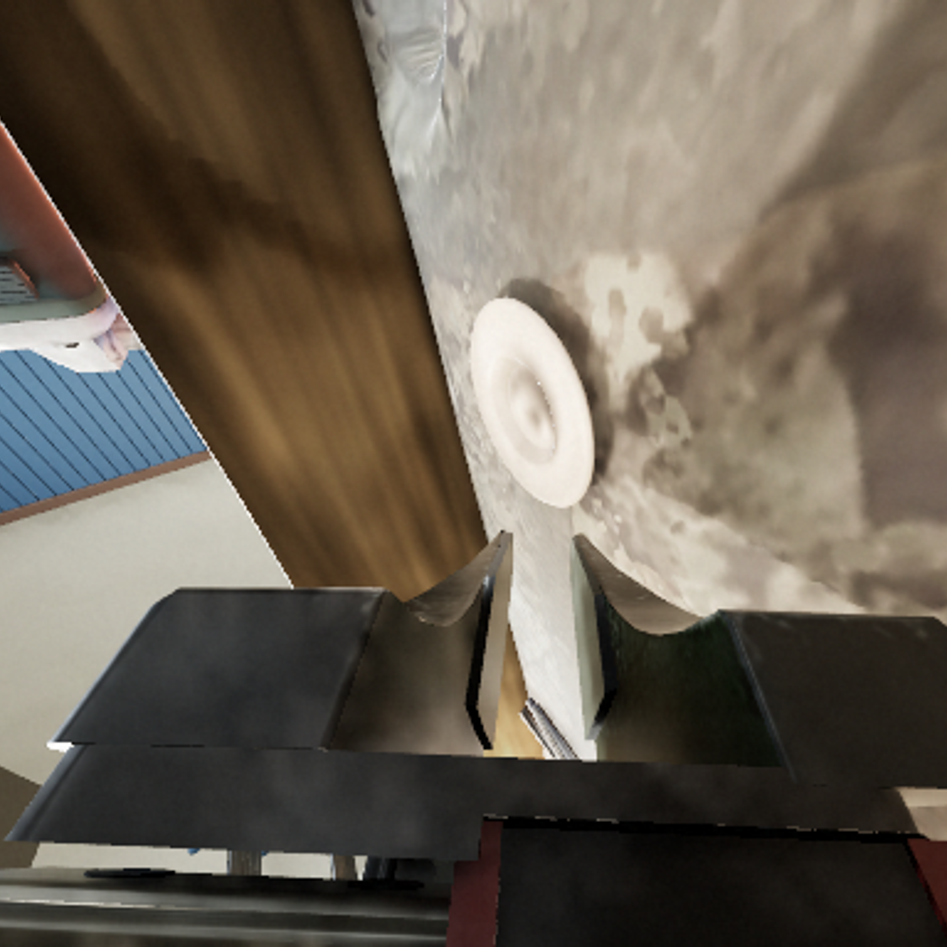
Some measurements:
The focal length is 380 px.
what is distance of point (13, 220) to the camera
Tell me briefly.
Its depth is about 18.7 centimeters.
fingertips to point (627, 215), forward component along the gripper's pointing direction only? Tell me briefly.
About 4.5 centimeters along the axis.
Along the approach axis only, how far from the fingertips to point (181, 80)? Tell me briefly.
Looks like 15.8 centimeters.
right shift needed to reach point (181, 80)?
no
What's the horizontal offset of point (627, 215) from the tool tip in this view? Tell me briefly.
2.2 centimeters to the right.
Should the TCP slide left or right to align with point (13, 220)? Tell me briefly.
left
